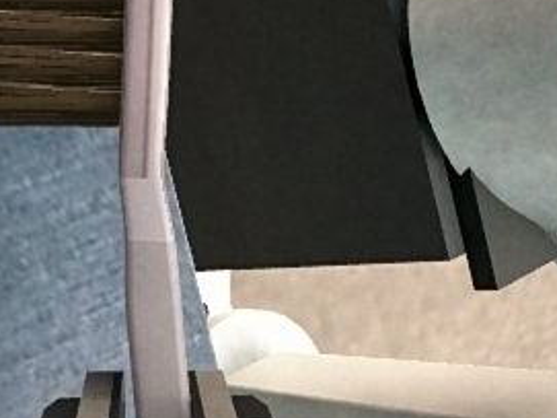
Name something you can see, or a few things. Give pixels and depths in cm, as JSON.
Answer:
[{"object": "pale pink brush", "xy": [54, 11], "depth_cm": 13.6}]

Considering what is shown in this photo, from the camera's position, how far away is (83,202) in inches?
9.11

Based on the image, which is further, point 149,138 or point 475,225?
point 475,225

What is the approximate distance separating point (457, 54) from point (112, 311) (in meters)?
0.156

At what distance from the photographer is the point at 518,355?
159.1 centimetres

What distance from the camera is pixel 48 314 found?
22.1cm

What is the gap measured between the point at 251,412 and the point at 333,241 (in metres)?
0.235

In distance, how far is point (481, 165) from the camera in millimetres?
329

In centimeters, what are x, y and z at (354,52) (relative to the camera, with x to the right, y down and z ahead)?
(2.8, -6.0, 34.2)

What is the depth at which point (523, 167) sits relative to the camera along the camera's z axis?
0.325 metres

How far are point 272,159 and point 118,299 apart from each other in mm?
167

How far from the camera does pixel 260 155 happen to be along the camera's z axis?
39.6 centimetres

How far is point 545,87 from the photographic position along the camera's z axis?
30.2 centimetres

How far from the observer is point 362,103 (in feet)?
1.134

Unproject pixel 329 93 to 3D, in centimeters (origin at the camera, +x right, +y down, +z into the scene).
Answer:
(2.0, -4.6, 35.6)

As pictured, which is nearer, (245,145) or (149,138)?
(149,138)

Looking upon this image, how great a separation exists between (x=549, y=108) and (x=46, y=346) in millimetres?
186

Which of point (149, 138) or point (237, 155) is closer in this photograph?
point (149, 138)
